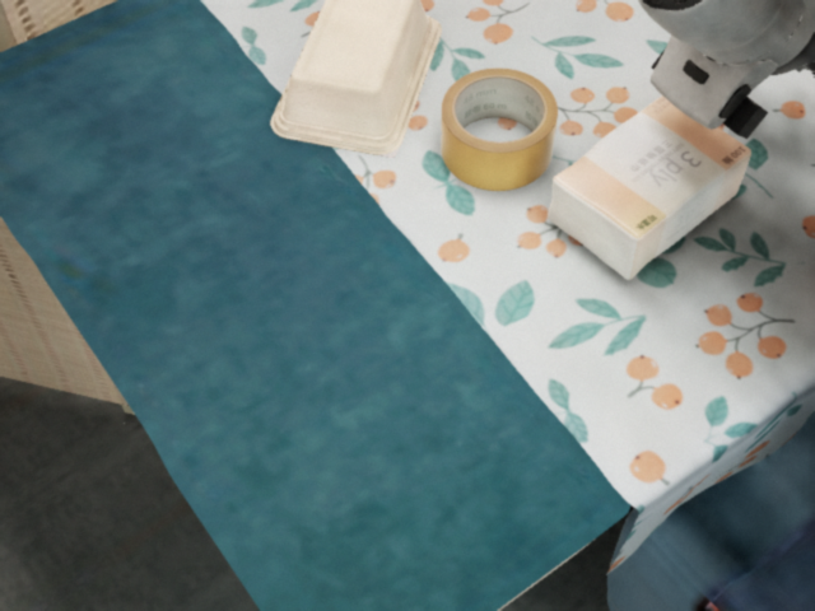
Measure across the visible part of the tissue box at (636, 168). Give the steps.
True span: about 10.4 cm
Edge pixels: (608, 133), (688, 232)
Apparent span = sqrt((688 - 608)^2 + (232 - 133)^2) = 127 px
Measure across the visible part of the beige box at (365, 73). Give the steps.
True span: about 11.6 cm
Edge pixels: (301, 51), (420, 93)
Apparent span = sqrt((420 - 301)^2 + (93 - 51)^2) = 126 px
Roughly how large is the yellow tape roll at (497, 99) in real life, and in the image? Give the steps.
True span: about 10.9 cm
Edge pixels: (496, 190), (501, 68)
Apparent span = sqrt((501 - 496)^2 + (190 - 68)^2) = 122 px
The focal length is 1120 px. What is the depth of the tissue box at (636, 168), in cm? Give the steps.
Distance = focal length * true span / apparent span = 1120 * 10.4 / 127 = 91.7 cm
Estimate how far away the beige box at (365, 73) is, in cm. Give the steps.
Distance = focal length * true span / apparent span = 1120 * 11.6 / 126 = 103.1 cm
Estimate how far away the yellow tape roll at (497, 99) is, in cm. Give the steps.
Distance = focal length * true span / apparent span = 1120 * 10.9 / 122 = 100.1 cm
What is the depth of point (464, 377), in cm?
85.3
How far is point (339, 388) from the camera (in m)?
0.85
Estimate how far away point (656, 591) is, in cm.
121.5
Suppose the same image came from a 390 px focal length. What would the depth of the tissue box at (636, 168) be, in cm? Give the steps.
Distance = focal length * true span / apparent span = 390 * 10.4 / 127 = 31.9 cm
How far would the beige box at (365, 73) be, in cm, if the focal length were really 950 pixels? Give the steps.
Distance = focal length * true span / apparent span = 950 * 11.6 / 126 = 87.5 cm
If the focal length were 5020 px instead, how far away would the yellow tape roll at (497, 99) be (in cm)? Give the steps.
Distance = focal length * true span / apparent span = 5020 * 10.9 / 122 = 448.5 cm
